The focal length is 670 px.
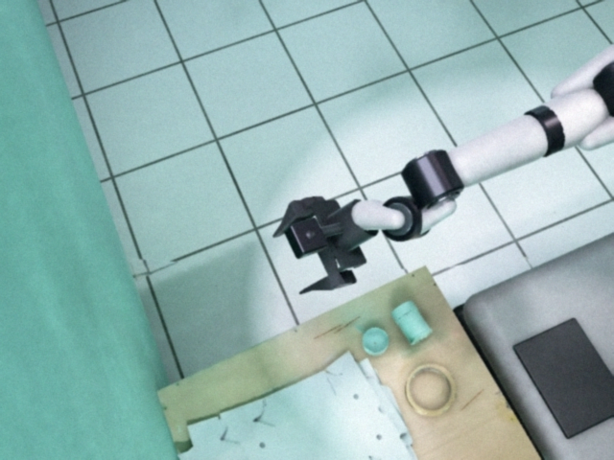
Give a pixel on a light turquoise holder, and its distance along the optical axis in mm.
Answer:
(413, 321), 1238 mm

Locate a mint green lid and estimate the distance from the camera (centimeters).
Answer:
[370,338], 126.9 centimeters

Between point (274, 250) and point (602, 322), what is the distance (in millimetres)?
755

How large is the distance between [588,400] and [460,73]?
0.984 meters

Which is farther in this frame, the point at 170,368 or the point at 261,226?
the point at 261,226

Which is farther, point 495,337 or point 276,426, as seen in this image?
point 495,337

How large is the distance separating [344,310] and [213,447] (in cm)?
34.9

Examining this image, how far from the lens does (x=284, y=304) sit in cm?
160.5

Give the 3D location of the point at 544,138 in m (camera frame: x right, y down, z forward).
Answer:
(0.297, -0.115, 0.842)

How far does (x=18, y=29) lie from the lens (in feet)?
4.359

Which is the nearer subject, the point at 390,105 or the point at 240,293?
the point at 240,293

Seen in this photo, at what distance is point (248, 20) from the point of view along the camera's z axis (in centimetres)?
199.4

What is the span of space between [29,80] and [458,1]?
1325 mm

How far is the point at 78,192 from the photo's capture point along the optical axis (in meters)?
1.254

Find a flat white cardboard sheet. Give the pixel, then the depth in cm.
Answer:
(375, 387), 121.7 cm

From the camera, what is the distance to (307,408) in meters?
1.200

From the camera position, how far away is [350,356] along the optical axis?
4.079 feet

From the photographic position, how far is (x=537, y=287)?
141.4 cm

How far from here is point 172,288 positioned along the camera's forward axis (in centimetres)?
162.5

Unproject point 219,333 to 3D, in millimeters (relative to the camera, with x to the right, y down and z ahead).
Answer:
(-206, 242, 1576)
